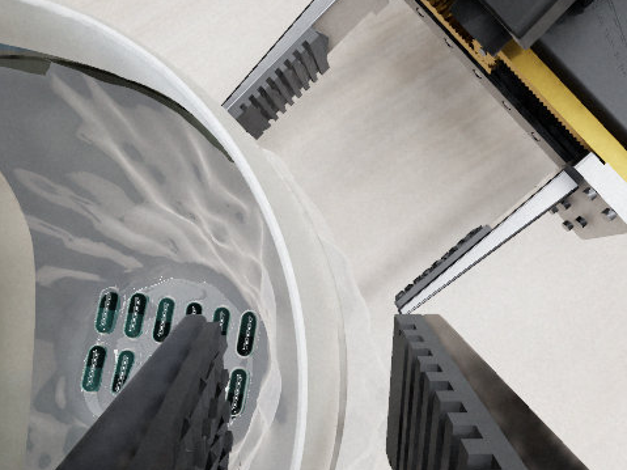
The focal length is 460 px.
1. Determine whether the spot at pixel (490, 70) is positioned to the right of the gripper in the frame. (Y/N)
Y
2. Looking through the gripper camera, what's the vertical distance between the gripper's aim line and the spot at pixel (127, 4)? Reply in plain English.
Target offset 10.3 centimeters up.
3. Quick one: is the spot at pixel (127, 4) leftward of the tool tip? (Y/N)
Y
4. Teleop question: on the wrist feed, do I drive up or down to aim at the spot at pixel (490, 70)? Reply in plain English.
Up, in the camera frame.
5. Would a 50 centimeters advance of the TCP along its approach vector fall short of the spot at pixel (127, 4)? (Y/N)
N
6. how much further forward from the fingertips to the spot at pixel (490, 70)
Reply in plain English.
About 9.7 centimeters along the axis.
